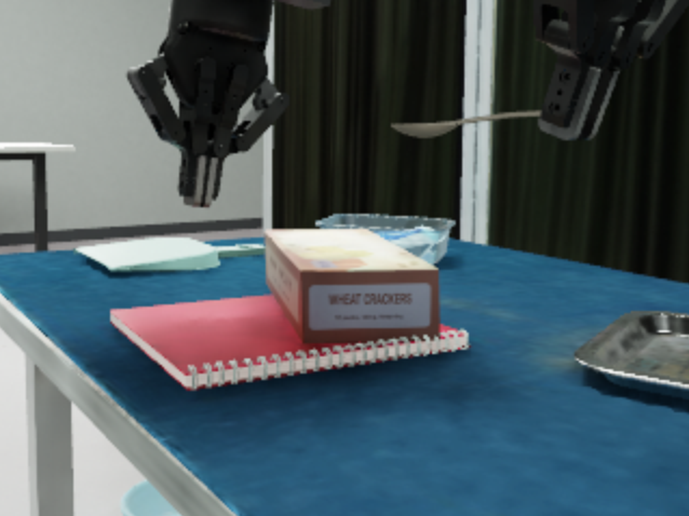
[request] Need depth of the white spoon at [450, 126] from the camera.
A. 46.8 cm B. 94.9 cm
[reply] A. 46.8 cm
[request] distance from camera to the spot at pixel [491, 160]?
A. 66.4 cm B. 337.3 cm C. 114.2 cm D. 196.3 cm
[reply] C. 114.2 cm
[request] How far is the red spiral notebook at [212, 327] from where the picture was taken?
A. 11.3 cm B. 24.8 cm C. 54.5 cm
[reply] C. 54.5 cm
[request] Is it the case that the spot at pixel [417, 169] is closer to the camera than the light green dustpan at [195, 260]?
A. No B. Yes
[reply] A. No
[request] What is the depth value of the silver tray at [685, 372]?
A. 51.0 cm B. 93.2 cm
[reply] A. 51.0 cm
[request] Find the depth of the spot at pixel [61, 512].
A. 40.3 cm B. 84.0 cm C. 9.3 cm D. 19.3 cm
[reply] B. 84.0 cm
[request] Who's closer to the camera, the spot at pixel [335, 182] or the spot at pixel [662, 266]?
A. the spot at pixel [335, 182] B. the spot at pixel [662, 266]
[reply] B. the spot at pixel [662, 266]
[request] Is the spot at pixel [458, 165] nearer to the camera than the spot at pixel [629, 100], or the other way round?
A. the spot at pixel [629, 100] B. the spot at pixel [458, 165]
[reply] A. the spot at pixel [629, 100]
